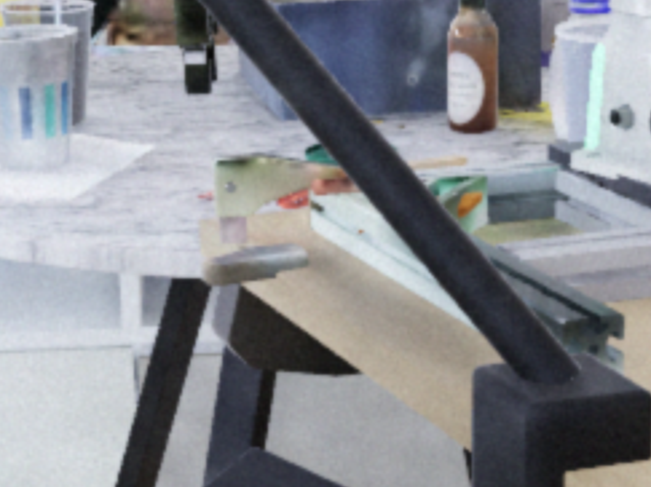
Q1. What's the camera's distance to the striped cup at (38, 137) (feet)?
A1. 6.7 feet

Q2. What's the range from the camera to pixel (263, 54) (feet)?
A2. 3.9 feet

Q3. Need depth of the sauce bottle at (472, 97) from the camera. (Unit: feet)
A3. 7.1 feet

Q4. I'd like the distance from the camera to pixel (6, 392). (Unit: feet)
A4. 9.1 feet

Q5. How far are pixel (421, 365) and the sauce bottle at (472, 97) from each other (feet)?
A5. 3.0 feet

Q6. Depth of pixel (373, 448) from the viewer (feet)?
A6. 9.3 feet

